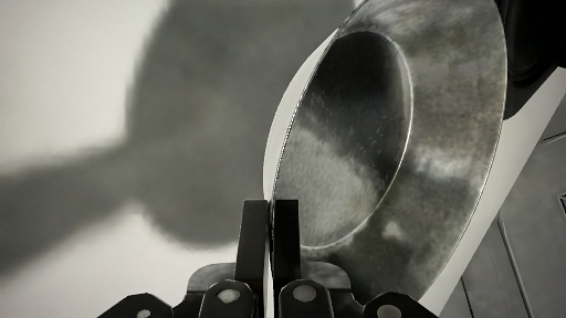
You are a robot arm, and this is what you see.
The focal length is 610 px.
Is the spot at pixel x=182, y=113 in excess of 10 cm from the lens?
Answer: Yes
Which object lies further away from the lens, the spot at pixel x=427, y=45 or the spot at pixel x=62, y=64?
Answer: spot at pixel x=427, y=45
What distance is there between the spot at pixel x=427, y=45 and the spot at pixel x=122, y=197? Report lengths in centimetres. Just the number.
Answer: 13.0
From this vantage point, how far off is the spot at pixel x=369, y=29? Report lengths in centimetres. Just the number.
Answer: 21.8
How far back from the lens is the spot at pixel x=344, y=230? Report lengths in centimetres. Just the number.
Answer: 24.5
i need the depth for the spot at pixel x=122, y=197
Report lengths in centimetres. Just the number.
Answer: 23.1
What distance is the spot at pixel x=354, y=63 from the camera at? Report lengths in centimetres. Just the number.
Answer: 21.7
